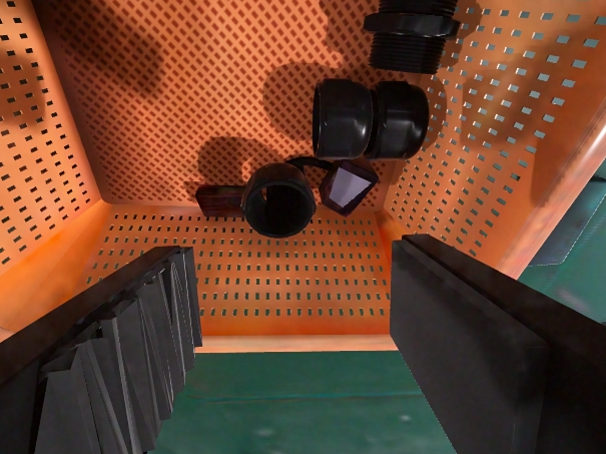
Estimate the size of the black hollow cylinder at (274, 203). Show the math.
True span ≈ 4.1 cm
Edge pixels: (251, 227), (304, 174)
Apparent span = √((304 - 251)² + (227 - 174)²) = 75 px
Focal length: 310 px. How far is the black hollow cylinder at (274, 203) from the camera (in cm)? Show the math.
Distance = focal length · true span / apparent span = 310 · 4.1 / 75 = 16.9 cm
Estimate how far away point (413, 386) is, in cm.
40.0
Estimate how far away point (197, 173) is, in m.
0.197
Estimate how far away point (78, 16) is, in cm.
14.5
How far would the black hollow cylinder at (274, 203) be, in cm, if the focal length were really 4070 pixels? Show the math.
Distance = focal length · true span / apparent span = 4070 · 4.1 / 75 = 222.5 cm
